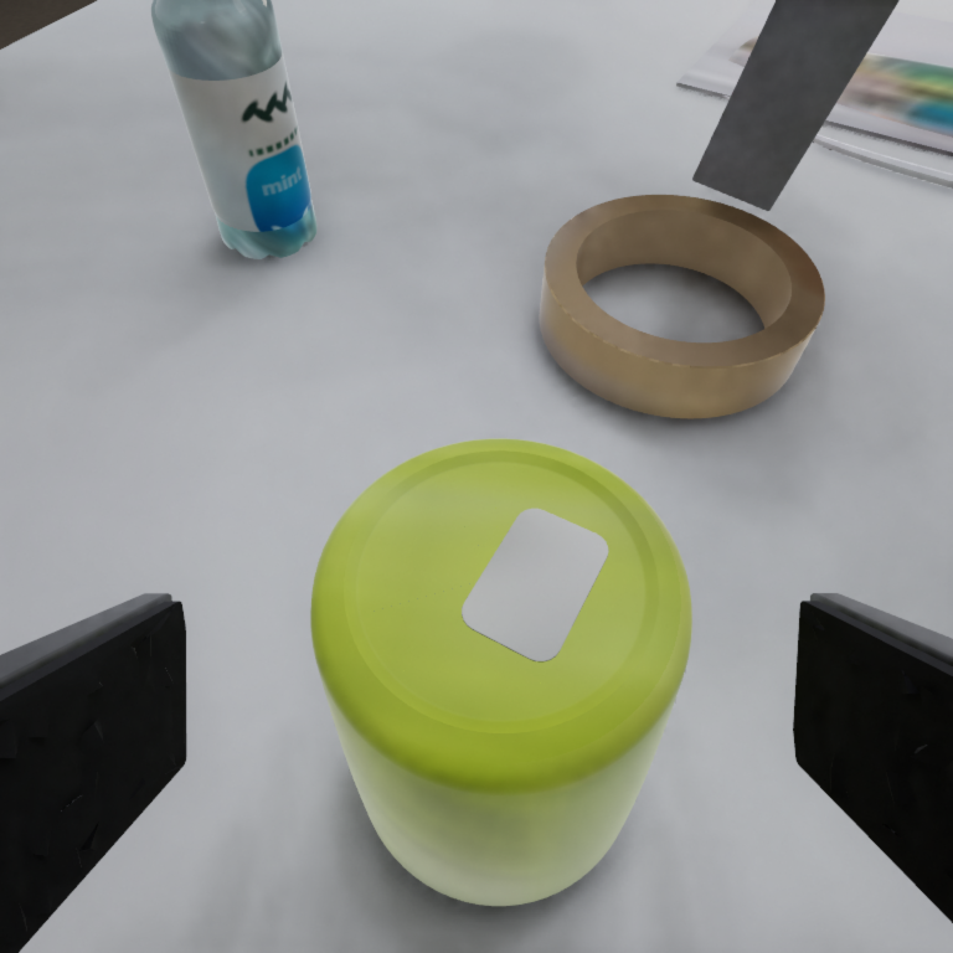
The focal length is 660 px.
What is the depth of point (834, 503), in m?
0.21
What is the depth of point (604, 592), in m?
0.09
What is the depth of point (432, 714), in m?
0.08
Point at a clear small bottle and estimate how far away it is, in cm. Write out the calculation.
Position in the image: (237, 112)
Edges: (188, 135), (295, 113)
Apparent size = √((295 − 188)² + (135 − 113)²) = 109 px
Real size ≈ 3.9 cm
Depth = focal length × real size / apparent size = 660 × 3.9 / 109 = 23.6 cm
